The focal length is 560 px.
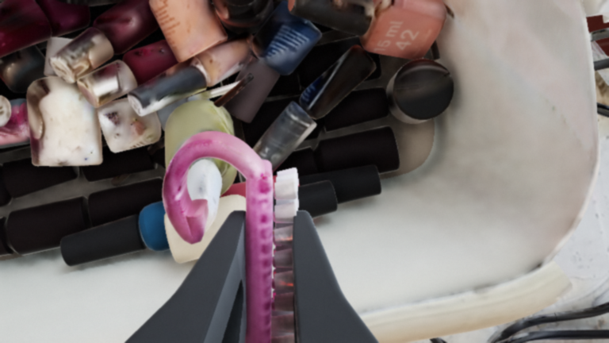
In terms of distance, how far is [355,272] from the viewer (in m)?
0.197

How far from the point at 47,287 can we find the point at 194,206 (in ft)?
0.543

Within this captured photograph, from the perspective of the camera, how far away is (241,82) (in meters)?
0.255

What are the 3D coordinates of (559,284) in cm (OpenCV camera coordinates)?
(7.6, 3.4, 16.6)

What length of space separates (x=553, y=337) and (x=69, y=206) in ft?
0.847

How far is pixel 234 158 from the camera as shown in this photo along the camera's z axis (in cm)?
11.3

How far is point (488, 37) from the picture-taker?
22.7cm

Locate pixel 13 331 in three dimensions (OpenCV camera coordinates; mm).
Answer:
(-108, 60, 208)

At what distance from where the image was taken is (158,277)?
24.2 centimetres

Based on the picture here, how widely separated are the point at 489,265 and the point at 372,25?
129mm

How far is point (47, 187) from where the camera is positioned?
28.8 centimetres

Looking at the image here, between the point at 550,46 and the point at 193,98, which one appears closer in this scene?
the point at 550,46

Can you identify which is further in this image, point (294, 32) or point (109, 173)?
point (109, 173)

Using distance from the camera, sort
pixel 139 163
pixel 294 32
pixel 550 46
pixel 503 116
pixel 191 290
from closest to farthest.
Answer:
pixel 191 290, pixel 550 46, pixel 503 116, pixel 294 32, pixel 139 163

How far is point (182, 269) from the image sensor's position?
24.6 cm

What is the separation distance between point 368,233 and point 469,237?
46 millimetres

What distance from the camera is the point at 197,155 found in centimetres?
11.3

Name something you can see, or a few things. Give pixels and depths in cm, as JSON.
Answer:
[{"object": "blue polish bottle", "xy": [138, 237], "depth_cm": 26.3}, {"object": "black cylinder", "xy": [423, 86], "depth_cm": 26.7}, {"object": "dark nail polish bottle", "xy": [350, 73], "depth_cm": 26.9}, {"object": "pink nail brush", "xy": [271, 323], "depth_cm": 12.5}]
